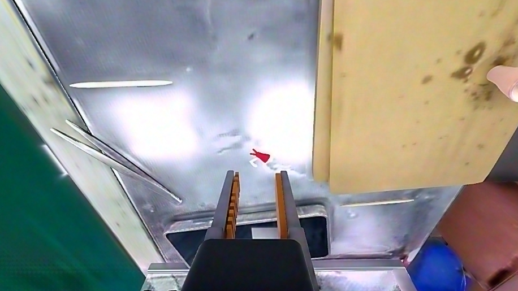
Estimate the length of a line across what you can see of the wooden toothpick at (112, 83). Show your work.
True size ≈ 6.7 cm
Edge pixels: (69, 85), (172, 82)
Size in pixels = sqrt((172 - 69)^2 + (85 - 82)^2) = 103 px
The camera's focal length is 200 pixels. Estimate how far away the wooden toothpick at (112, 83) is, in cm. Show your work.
Depth = focal length * true size / size in pixels = 200 * 6.7 / 103 = 13.0 cm
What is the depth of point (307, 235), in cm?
19.7
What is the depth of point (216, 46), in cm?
11.7
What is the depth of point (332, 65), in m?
0.113
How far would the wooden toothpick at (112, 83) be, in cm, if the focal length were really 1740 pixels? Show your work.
Depth = focal length * true size / size in pixels = 1740 * 6.7 / 103 = 113.2 cm
